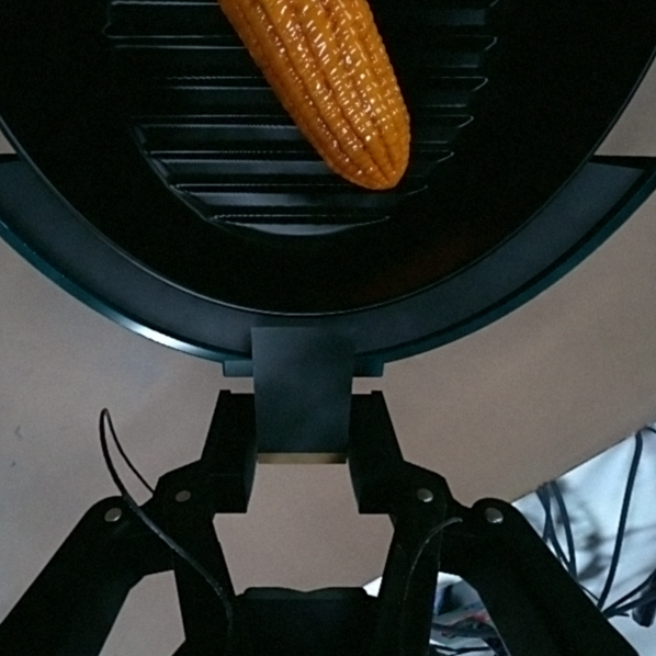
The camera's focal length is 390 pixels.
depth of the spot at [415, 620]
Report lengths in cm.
Its depth is about 8.0 centimetres.
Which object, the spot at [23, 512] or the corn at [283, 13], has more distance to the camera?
It would be the spot at [23, 512].
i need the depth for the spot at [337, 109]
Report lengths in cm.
15.4 centimetres, roughly.
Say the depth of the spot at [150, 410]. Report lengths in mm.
Somewhere near 285 millimetres.
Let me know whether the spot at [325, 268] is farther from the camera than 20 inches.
No
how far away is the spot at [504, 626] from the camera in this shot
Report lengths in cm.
That's 10.2 centimetres.
